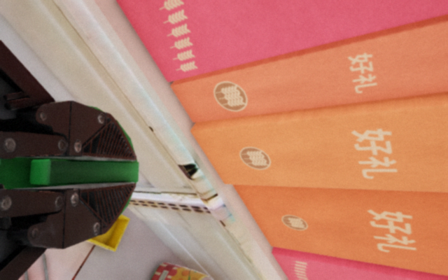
What's the camera's distance to the orange cardboard box at [333, 138] in inches?
13.5 inches
The orange cardboard box at [333, 138] is on the left or the right of the end effector?
right
Work out whether, in its camera frame, the gripper shifts up or down to point straight at the orange cardboard box at [333, 138].
up
